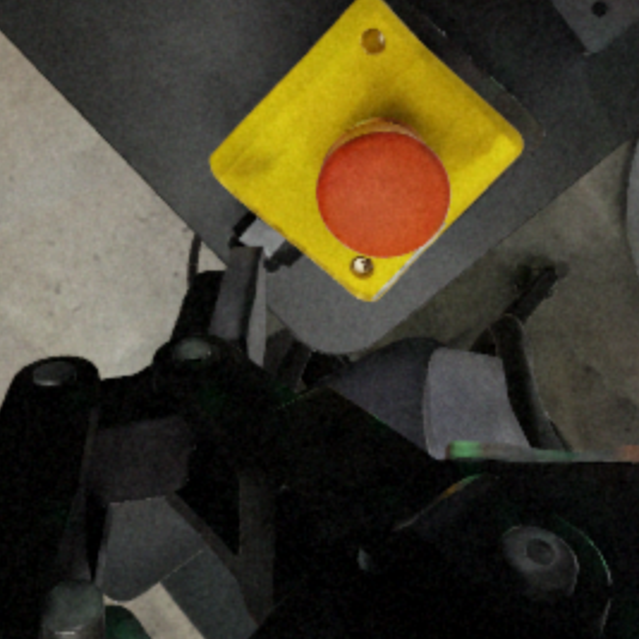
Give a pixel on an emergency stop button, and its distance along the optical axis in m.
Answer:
[403,204], 0.208 m

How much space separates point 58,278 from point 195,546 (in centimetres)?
62.8

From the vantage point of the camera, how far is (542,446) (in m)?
0.642

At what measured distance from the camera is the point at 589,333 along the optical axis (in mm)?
1226

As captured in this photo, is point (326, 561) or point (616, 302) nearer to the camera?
point (326, 561)

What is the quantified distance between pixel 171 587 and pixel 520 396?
0.456 meters

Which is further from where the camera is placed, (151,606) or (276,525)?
(151,606)

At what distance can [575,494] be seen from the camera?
93mm

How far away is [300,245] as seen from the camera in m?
0.262

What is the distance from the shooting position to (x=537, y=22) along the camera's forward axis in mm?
287

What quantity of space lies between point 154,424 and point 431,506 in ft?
0.151

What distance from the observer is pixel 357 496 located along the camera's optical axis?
8.2 centimetres

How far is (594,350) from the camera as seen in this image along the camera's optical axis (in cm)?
123.6

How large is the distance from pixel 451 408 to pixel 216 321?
573mm

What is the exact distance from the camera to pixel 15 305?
1177mm

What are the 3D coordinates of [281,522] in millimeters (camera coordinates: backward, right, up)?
(-96, -5, -24)

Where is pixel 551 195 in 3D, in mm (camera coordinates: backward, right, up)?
(-312, 95, 51)

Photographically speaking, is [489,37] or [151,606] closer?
[489,37]
